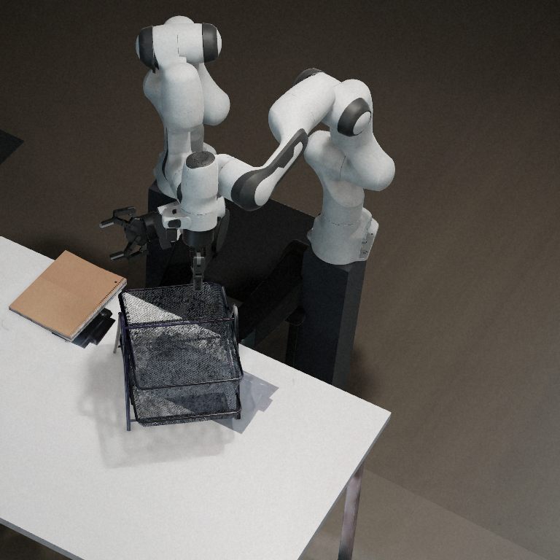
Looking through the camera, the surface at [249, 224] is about 5.51 meters away.
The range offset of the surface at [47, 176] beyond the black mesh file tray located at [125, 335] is 1.75 meters.
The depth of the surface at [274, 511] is 4.44 meters.
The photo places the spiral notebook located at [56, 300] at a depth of 4.84 meters.
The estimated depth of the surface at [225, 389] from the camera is 4.48 meters.
